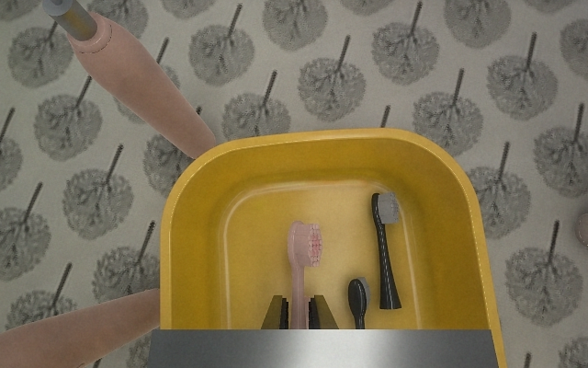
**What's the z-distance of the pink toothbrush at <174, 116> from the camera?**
about 18.1 centimeters

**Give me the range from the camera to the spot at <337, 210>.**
about 24.4 centimeters

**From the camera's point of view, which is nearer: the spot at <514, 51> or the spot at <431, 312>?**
the spot at <431, 312>

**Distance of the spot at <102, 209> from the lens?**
about 25.0 centimeters

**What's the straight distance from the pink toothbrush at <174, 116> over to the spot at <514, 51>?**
about 24.8 centimeters

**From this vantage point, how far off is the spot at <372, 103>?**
about 25.9 centimeters

